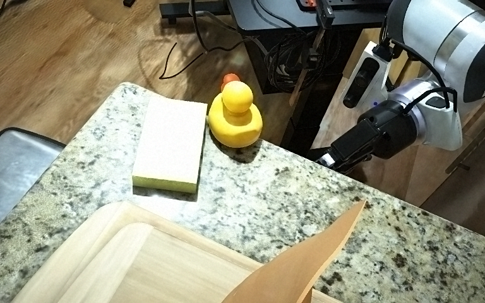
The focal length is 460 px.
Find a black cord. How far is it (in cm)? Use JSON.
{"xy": [259, 1], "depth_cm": 86.6}
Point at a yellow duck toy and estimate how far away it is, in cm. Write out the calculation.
Position in the image: (235, 96)
Edges: (221, 85), (244, 146)
Size in pixels = sqrt((244 - 221)^2 + (146 - 85)^2) = 65 px
True size: about 7.6 cm
Distance from the camera = focal length * true size / size in pixels = 460 * 7.6 / 65 = 53.8 cm
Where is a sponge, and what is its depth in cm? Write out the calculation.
Position in the image: (183, 134)
Edges: (139, 140), (201, 148)
Size in pixels = sqrt((201 - 139)^2 + (148 - 140)^2) = 63 px
True size: about 7.0 cm
Distance from the camera = focal length * true size / size in pixels = 460 * 7.0 / 63 = 51.1 cm
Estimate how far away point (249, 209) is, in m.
0.509
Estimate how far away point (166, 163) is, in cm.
50.2
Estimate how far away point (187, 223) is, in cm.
48.9
